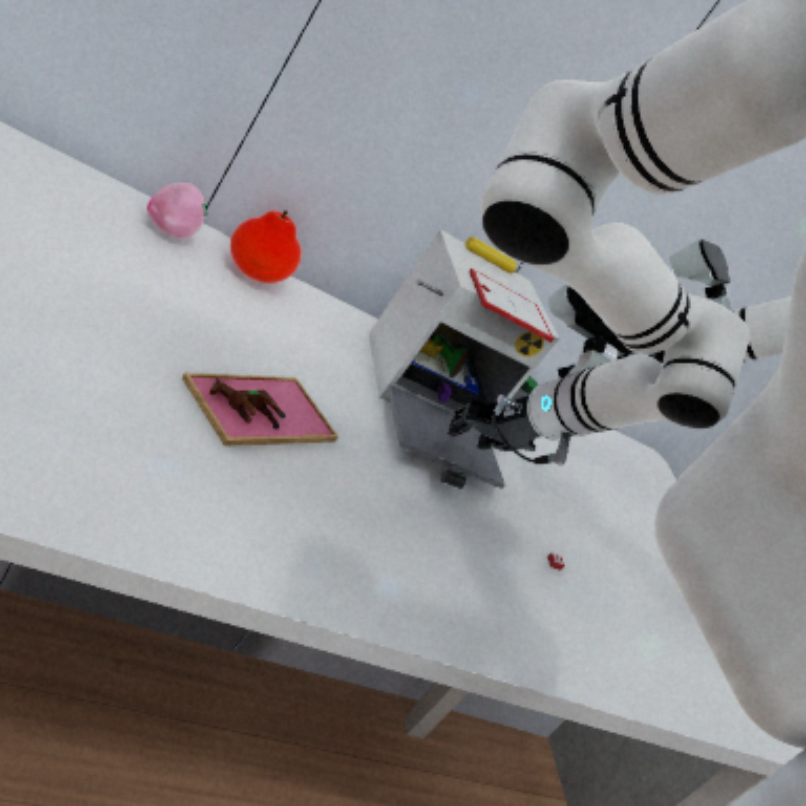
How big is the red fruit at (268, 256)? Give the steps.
Actual span ≈ 8.4 cm
Edges: (254, 216), (278, 283)
Apparent span = √((278 - 254)² + (283 - 216)²) = 71 px
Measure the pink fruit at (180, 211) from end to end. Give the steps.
Actual span ≈ 6.1 cm
Edges: (159, 190), (199, 229)
Apparent span = √((199 - 159)² + (229 - 190)²) = 56 px
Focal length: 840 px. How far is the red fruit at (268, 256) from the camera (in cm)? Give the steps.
Depth = focal length × actual span / apparent span = 840 × 8.4 / 71 = 99.4 cm
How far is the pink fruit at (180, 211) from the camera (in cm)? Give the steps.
Depth = focal length × actual span / apparent span = 840 × 6.1 / 56 = 91.5 cm
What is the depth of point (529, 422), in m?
0.819
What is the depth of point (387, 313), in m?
1.084
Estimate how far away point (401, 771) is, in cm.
157.5
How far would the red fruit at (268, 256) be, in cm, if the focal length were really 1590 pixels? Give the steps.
Depth = focal length × actual span / apparent span = 1590 × 8.4 / 71 = 188.1 cm
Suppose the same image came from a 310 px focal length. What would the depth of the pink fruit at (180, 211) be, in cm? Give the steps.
Depth = focal length × actual span / apparent span = 310 × 6.1 / 56 = 33.8 cm
